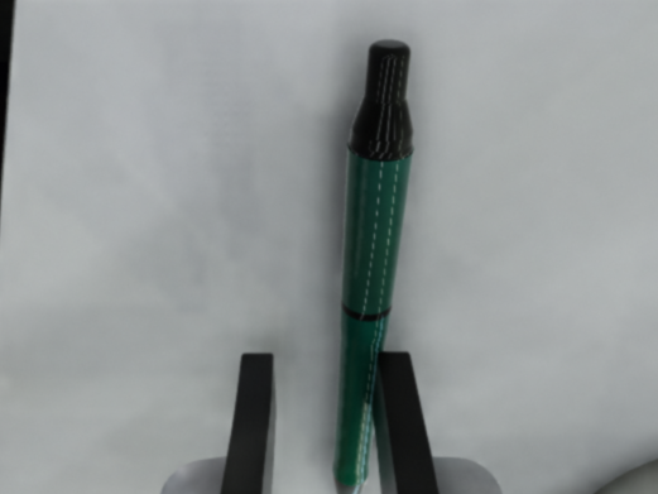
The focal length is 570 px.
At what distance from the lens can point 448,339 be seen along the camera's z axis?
0.466ft

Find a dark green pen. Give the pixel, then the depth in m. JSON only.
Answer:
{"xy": [370, 258], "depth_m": 0.109}

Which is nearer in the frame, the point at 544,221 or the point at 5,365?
the point at 544,221

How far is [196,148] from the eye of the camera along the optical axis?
11.3 cm

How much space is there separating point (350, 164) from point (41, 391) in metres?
0.110

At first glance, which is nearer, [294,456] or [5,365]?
[5,365]

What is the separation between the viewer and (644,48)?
4.09 inches

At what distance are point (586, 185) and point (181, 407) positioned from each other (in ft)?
0.379

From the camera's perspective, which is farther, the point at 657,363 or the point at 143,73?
the point at 657,363

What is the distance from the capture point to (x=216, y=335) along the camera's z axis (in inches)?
5.53

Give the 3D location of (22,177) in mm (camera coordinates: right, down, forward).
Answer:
(-64, -14, 116)

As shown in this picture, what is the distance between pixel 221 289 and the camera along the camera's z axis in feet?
0.435

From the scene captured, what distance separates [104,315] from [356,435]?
0.229ft

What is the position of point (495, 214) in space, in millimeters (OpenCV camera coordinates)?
(36, -7, 122)

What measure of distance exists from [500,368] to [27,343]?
121 mm

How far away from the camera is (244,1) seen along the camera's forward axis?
0.322ft

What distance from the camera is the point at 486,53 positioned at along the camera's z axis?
0.104 m

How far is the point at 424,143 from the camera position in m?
0.113
